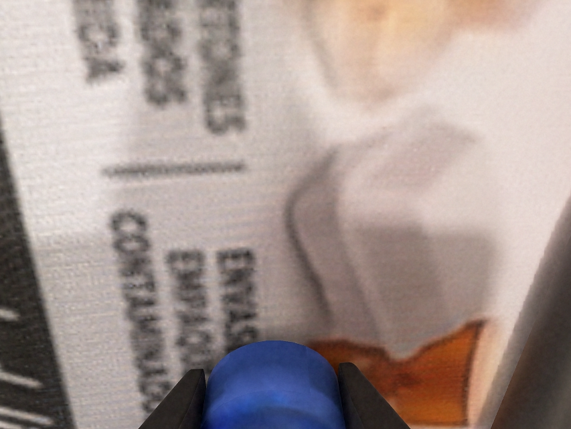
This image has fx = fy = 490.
The depth of the point at (196,342) exceeds that of the point at (353,48) by 0.022 m.
In camera coordinates, the point at (91,309) has a depth of 0.101 m.
The point at (371,399) lies at roughly 0.084 m from the camera.
The range from the camera to the point at (55,246) is 0.095 m.
As the crow flies, the point at (55,246) to the point at (478,74) is 0.085 m.
